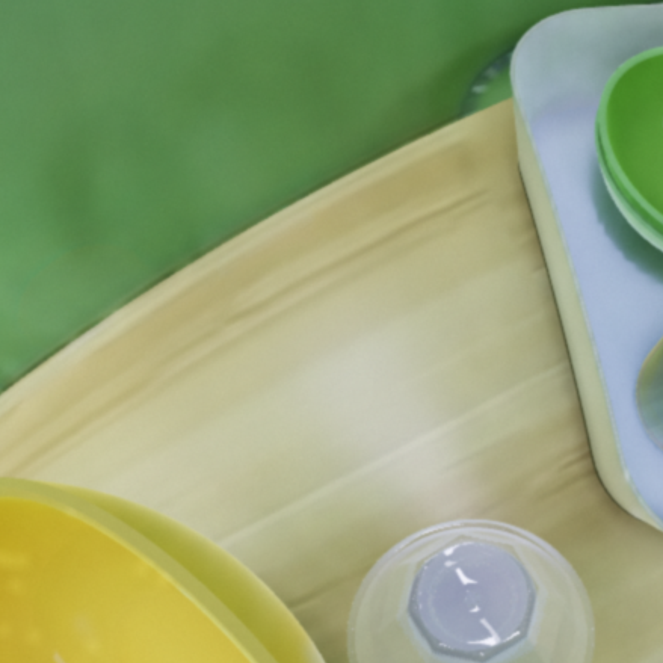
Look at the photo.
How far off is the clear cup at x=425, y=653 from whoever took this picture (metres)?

0.229 metres or so.

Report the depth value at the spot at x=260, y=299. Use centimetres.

Looks like 32.1 centimetres.

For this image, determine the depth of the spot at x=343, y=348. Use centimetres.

Depth: 30.2 centimetres.

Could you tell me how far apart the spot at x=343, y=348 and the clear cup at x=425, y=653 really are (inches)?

I'd say 6.1 inches.

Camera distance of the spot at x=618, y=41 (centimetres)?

It's roughly 25.7 centimetres from the lens.

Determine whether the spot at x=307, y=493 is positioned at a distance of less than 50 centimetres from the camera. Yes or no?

yes

